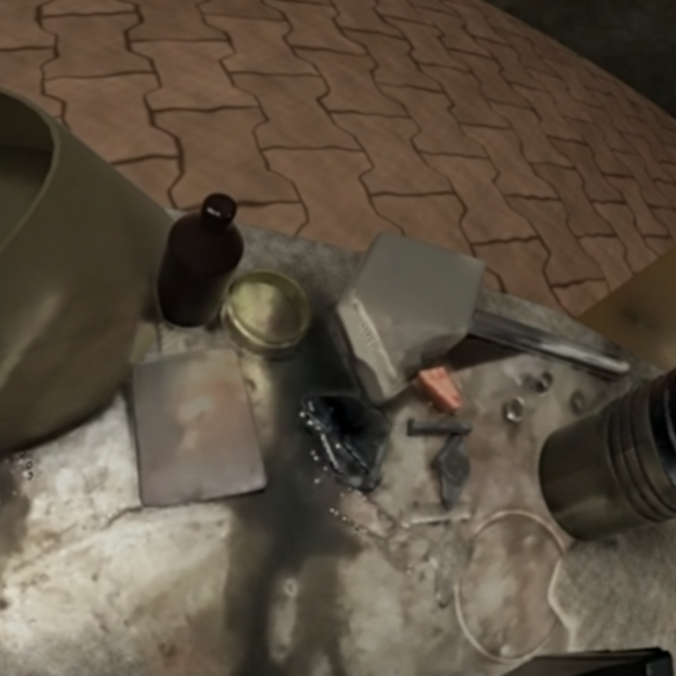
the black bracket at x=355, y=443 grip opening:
0.052 m
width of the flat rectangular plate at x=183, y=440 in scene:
0.076 m
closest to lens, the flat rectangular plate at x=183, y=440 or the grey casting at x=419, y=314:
the flat rectangular plate
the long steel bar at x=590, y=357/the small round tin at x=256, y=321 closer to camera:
the small round tin
